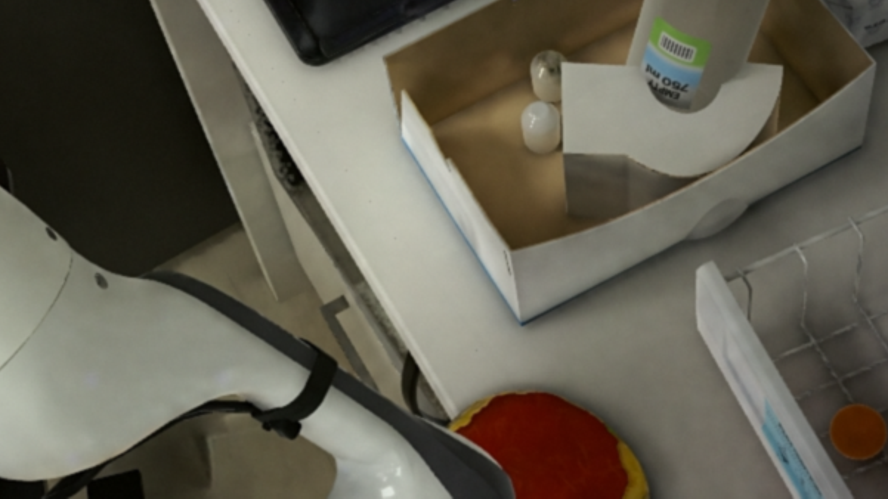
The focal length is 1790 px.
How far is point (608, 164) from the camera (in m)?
1.379
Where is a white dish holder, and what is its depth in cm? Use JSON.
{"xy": [773, 409], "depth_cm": 122.4}
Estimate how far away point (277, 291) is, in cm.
241.4
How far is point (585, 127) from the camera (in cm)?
138.0
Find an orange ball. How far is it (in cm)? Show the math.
Position in the image: (866, 427)
Opposite edges: (830, 431), (886, 431)
Apparent span = 886 - 830 = 56 px
True span ≈ 3.9 cm
Distance from the camera = focal length × true span / apparent span = 1790 × 3.9 / 56 = 124.7 cm
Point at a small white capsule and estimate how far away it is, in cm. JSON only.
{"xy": [538, 127], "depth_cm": 146.1}
